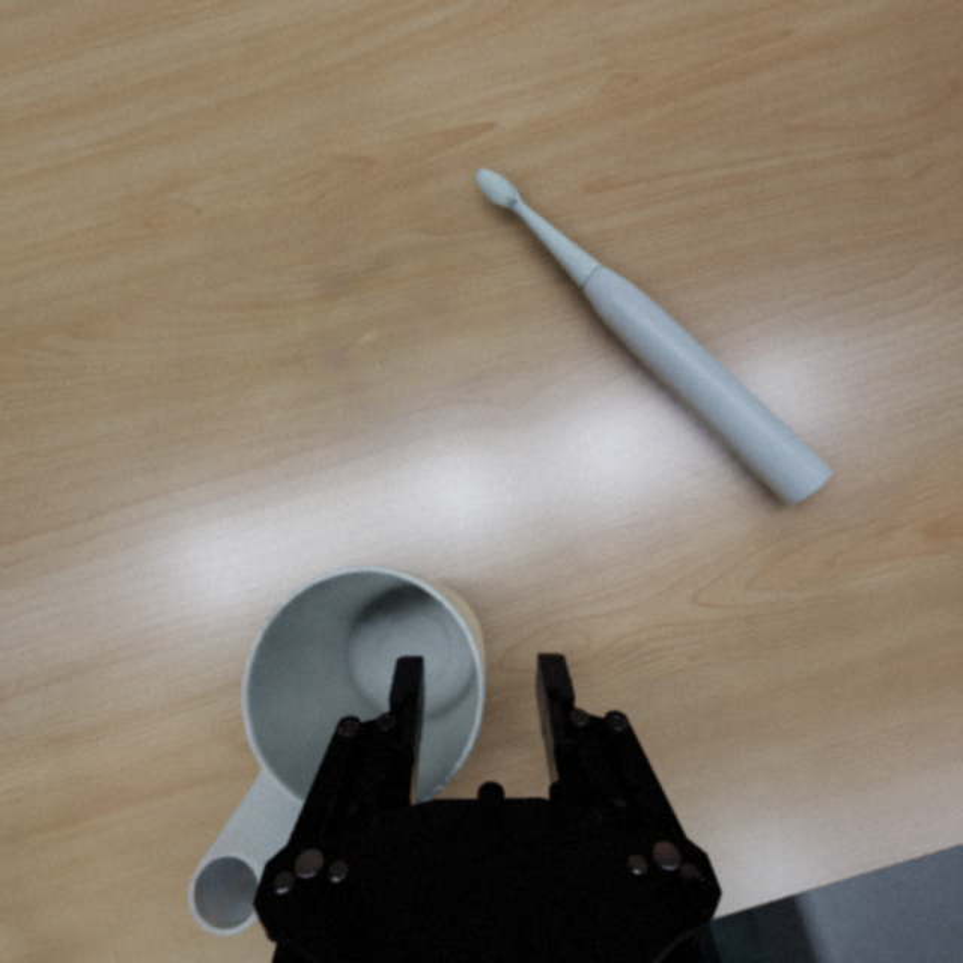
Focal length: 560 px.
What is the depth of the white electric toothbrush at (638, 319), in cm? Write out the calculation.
True span: about 21.9 cm
Endpoints: (483, 168), (815, 491)
Span in the image = sqrt((815 - 483)^2 + (491 - 168)^2) = 463 px
Depth = focal length * true span / span in the image = 560 * 21.9 / 463 = 26.5 cm
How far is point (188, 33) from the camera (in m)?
0.328
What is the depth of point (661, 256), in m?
0.293
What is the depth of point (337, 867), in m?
0.111
